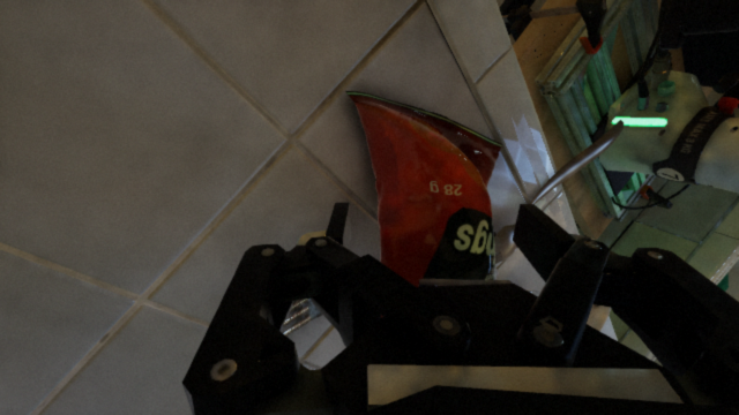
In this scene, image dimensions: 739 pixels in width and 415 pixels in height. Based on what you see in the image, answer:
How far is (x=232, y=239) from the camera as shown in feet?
0.55

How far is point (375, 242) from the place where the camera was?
0.703 ft

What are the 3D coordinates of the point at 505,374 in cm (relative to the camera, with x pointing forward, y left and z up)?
(6.5, -2.8, -3.5)

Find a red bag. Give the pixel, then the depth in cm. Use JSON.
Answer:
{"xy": [420, 156], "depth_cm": 15.5}

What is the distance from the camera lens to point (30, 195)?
0.12 metres

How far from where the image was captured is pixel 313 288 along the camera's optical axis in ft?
0.38

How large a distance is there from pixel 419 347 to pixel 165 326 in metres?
0.16

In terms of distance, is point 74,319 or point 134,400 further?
point 134,400

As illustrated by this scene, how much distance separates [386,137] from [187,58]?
0.309ft

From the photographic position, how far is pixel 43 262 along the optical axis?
0.437 feet

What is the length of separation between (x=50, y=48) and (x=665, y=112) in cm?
75.7

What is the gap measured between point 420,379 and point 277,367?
0.102ft

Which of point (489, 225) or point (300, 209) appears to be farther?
point (300, 209)

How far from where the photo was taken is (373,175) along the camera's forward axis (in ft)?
0.63

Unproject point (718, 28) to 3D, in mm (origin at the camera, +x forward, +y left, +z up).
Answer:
(192, -215, 110)

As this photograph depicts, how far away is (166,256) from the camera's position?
0.15 meters

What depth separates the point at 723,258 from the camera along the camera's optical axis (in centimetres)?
75.9

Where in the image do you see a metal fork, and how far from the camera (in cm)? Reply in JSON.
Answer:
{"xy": [599, 144], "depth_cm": 28.1}
